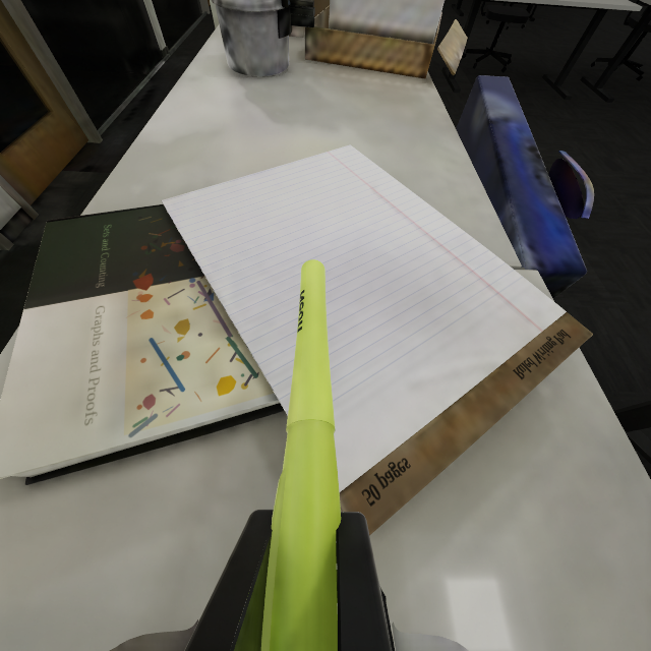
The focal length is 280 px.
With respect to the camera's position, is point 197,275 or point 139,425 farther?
point 197,275

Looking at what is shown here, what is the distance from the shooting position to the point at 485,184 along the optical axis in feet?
1.585

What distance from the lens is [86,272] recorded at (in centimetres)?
21.6

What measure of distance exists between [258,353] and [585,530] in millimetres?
227

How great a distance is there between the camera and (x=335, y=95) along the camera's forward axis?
48.1cm

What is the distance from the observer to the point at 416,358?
183 mm

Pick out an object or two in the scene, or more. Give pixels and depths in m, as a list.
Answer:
- brown cardboard packaging (353, 43): 0.521 m
- yellow green rod (307, 459): 0.064 m

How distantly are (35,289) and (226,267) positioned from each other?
0.139 m

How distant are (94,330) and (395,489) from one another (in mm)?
215

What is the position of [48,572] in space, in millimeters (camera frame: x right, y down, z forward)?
(-147, 131, 148)

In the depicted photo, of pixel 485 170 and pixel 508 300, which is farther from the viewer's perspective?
pixel 485 170

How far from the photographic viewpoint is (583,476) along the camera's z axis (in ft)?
0.603

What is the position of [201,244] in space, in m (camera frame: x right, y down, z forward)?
(-0.101, -0.066, 0.227)

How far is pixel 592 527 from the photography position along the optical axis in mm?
169

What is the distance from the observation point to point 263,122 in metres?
0.418

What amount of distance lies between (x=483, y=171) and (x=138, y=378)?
0.606 metres

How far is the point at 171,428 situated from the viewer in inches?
6.29

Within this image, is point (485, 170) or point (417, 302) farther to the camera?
point (485, 170)
